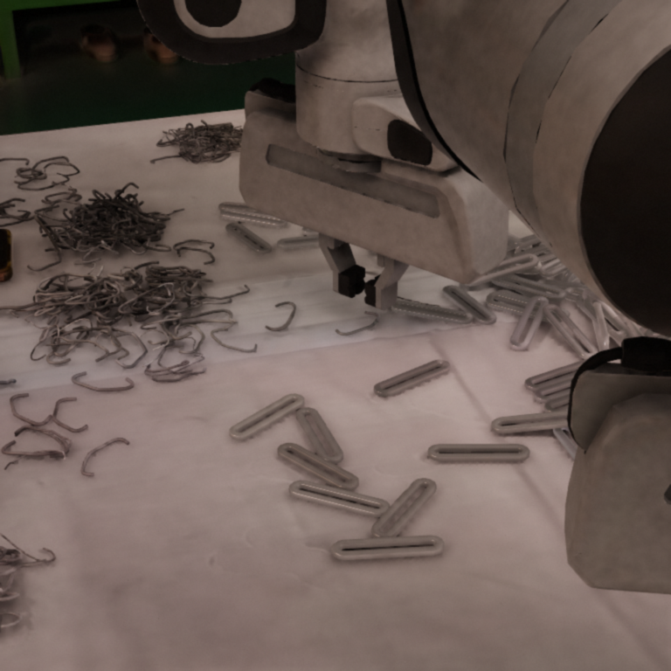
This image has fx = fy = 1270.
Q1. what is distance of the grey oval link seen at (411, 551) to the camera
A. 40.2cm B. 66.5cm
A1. B.

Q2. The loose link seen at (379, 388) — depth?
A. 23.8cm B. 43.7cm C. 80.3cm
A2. C.

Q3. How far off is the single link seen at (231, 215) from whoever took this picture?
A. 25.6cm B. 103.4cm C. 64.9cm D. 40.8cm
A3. B.

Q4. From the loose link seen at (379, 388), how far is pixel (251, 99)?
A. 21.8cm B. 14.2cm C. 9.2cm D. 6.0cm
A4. A.

